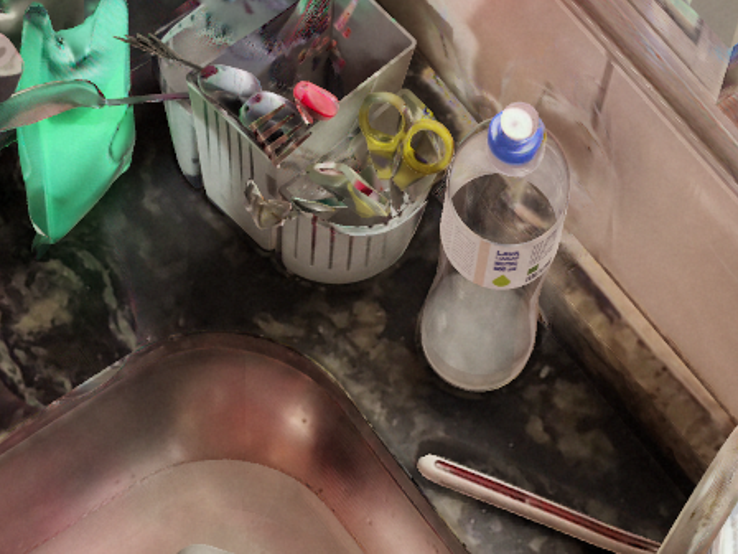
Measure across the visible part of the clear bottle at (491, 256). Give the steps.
Real size ≈ 5.4 cm
Endpoints: (440, 245), (548, 269)
Size in the image = √((548 - 440)² + (269 - 245)²) = 111 px
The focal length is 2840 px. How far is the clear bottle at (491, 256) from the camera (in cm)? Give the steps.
Depth = focal length × real size / size in the image = 2840 × 5.4 / 111 = 138.2 cm
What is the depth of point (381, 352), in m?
1.498
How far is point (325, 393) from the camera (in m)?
1.510
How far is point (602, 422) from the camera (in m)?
1.480
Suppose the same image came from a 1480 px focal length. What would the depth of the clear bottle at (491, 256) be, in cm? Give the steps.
Depth = focal length × real size / size in the image = 1480 × 5.4 / 111 = 72.0 cm
